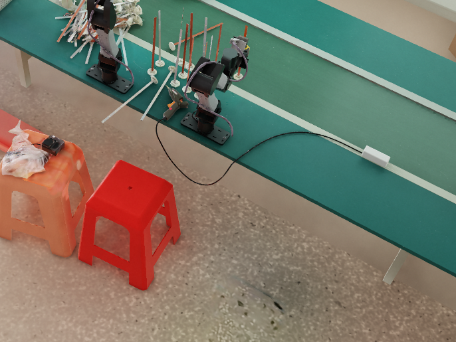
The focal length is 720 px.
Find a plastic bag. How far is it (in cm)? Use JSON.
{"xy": [24, 159], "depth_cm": 295.9}
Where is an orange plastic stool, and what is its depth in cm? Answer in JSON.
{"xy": [49, 200], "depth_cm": 299.2}
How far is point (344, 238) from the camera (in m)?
3.500
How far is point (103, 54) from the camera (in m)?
2.850
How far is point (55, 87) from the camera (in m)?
3.902
